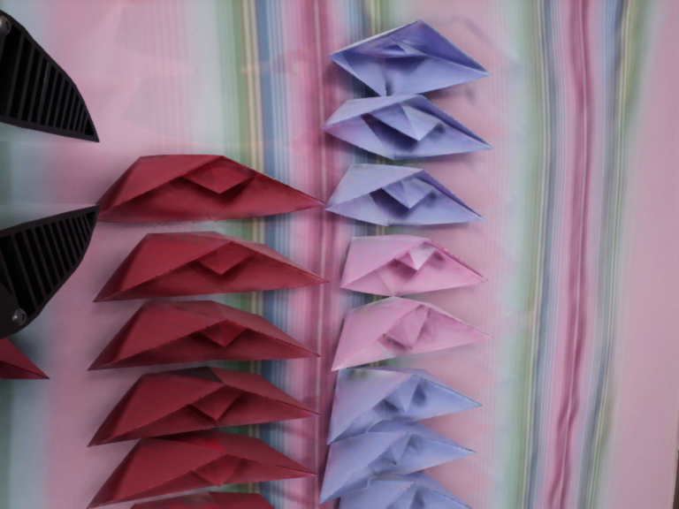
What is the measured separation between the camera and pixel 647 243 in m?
0.401

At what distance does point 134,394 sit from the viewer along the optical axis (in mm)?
251

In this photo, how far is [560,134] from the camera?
1.139 ft

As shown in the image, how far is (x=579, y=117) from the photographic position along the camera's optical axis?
1.156ft

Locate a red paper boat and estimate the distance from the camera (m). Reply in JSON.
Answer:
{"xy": [156, 175], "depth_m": 0.235}

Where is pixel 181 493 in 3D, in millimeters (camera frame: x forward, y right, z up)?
(274, -67, -102)

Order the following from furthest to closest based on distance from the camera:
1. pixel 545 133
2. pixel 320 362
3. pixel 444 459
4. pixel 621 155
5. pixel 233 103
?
pixel 621 155 > pixel 545 133 > pixel 444 459 > pixel 320 362 > pixel 233 103

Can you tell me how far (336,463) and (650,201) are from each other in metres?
0.256

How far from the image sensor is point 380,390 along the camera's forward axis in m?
0.286

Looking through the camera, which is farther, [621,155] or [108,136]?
[621,155]

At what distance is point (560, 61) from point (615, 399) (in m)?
0.211

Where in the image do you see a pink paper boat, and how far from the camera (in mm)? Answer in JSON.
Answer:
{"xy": [391, 324], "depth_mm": 280}

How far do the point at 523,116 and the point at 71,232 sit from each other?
0.246 m

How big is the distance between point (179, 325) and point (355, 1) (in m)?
0.163

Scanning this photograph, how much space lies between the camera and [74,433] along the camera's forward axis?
0.250 m

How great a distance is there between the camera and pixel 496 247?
1.100 feet

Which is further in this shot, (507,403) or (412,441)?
(507,403)

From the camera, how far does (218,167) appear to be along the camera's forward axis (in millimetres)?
253

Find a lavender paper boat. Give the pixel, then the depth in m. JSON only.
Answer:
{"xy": [385, 191], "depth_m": 0.286}

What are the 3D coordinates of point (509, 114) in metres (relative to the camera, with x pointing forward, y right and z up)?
(0.329, 0.088, 0.072)
